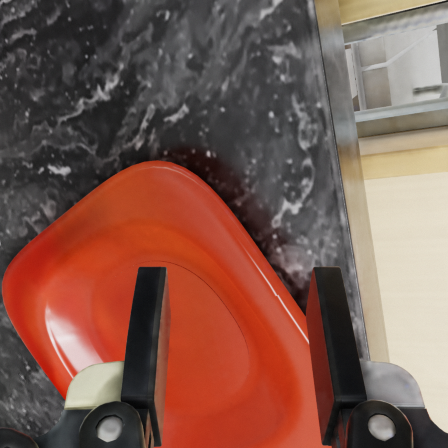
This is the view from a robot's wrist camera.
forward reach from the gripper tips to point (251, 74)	0.086 m
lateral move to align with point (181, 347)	0.024 m to the left
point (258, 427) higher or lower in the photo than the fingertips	lower
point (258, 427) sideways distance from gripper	0.012 m to the right
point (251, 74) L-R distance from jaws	0.006 m to the right
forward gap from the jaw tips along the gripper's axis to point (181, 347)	0.052 m
